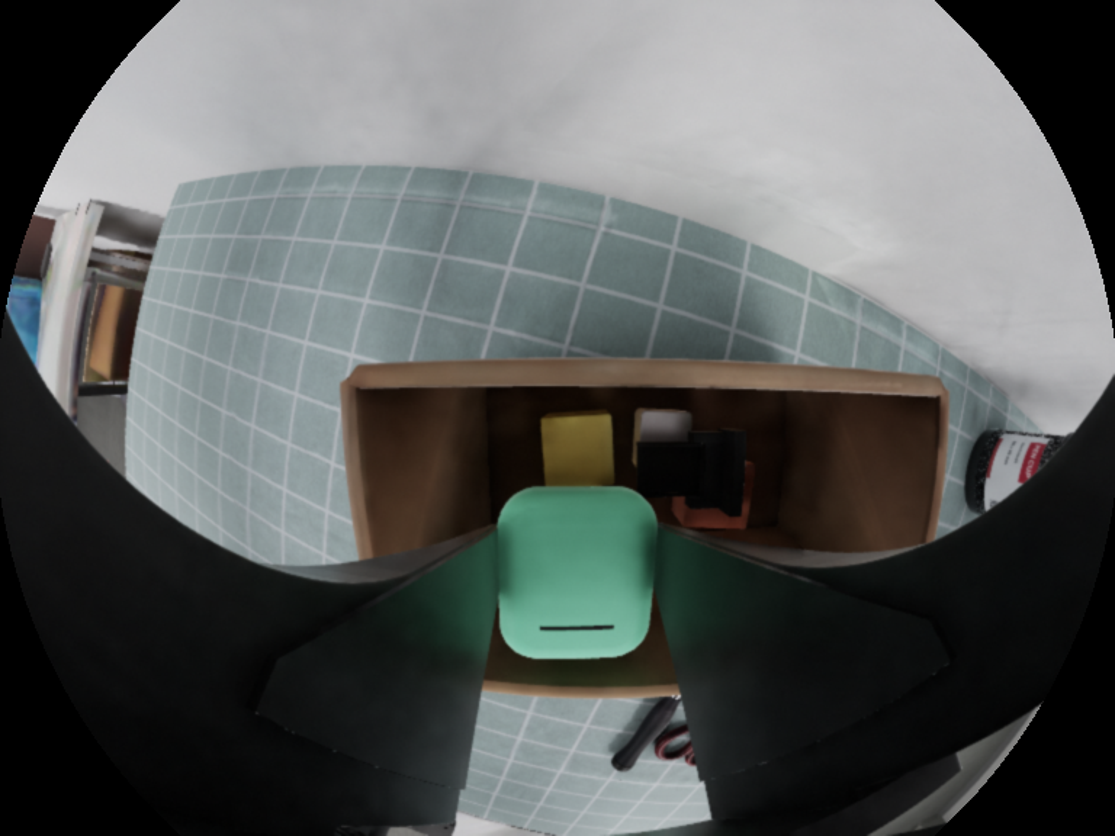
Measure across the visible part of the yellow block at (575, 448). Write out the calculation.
Actual size ~ 3.4 cm
Opposite edges: (543, 451), (612, 446)
Size in the image = sqrt((612 - 543)**2 + (451 - 446)**2) = 69 px
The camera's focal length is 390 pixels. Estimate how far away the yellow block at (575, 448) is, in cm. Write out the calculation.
Depth = focal length * actual size / size in the image = 390 * 3.4 / 69 = 19.2 cm
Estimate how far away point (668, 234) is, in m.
0.212
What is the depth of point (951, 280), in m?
0.123
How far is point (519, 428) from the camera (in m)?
0.222
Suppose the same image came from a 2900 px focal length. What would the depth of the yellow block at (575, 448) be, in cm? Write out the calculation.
Depth = focal length * actual size / size in the image = 2900 * 3.4 / 69 = 142.9 cm
